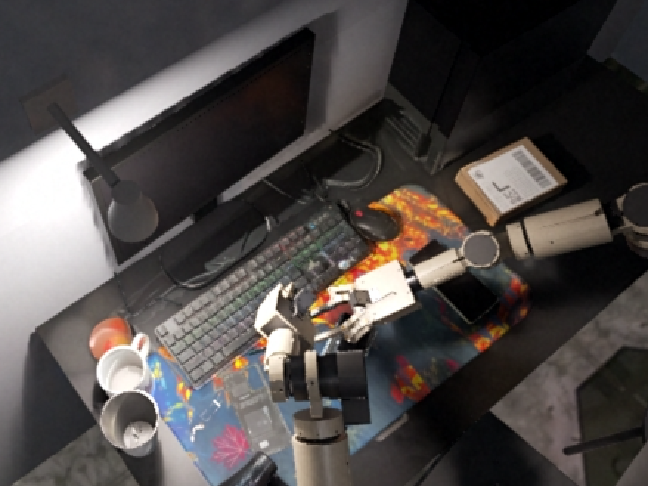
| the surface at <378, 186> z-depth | 1.53 m |
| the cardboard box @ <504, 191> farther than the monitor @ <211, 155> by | 0.27 m |
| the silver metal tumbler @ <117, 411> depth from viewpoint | 1.18 m |
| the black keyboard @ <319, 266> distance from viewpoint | 1.39 m |
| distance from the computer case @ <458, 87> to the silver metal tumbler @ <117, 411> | 0.82 m |
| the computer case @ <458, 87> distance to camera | 1.33 m |
